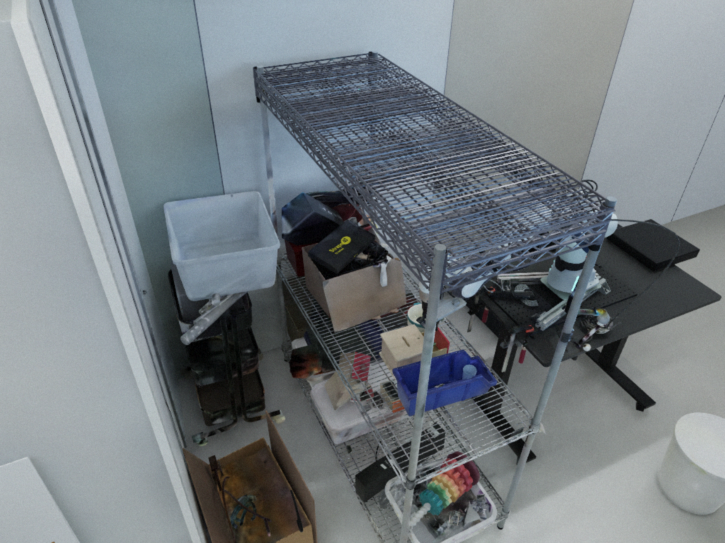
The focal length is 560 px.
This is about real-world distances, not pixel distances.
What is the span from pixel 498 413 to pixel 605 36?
6.758 feet

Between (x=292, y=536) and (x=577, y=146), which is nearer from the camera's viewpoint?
(x=292, y=536)

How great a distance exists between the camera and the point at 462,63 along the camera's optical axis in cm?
267.2

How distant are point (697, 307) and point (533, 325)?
0.775 m

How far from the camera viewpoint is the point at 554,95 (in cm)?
304.8

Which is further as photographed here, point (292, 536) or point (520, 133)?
point (520, 133)

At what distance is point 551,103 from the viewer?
10.078ft

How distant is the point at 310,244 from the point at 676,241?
1785mm

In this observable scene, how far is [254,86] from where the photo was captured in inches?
86.68

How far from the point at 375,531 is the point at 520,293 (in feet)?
3.788

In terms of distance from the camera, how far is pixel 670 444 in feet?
8.097

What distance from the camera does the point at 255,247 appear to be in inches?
101.59

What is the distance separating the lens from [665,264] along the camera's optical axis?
2626 mm

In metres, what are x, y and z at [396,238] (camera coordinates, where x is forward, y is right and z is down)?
(1.382, 0.083, -0.081)

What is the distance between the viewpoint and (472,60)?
268.5 cm

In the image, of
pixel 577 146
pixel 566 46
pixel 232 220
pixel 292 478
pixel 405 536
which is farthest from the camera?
pixel 577 146

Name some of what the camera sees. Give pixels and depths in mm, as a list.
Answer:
- white plastic tub (237, 241): 2598 mm
- black package (357, 240): 2373 mm
- cardboard box (364, 290): 2324 mm

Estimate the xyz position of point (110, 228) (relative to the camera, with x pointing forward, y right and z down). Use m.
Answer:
(1.445, -0.651, -0.113)
